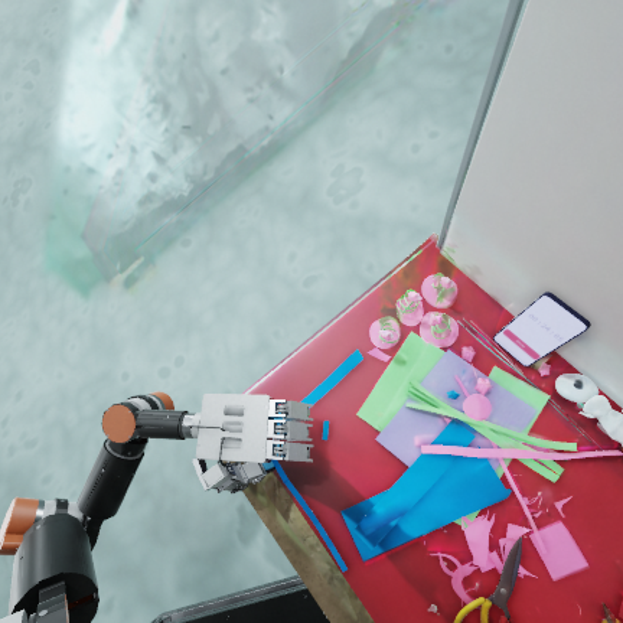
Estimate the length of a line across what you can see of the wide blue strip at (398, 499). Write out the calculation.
True size ~ 19.8 cm
Edge pixels: (361, 540), (440, 454)
Size in the image = sqrt((440 - 361)**2 + (540 - 454)**2) = 117 px
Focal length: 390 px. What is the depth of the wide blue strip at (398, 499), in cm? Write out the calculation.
Depth = focal length * true size / size in the image = 390 * 19.8 / 117 = 66.0 cm
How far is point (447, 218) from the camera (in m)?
0.658
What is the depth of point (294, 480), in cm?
72.5
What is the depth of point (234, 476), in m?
0.618
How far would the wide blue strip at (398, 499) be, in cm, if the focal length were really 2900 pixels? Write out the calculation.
Depth = focal length * true size / size in the image = 2900 * 19.8 / 117 = 490.8 cm
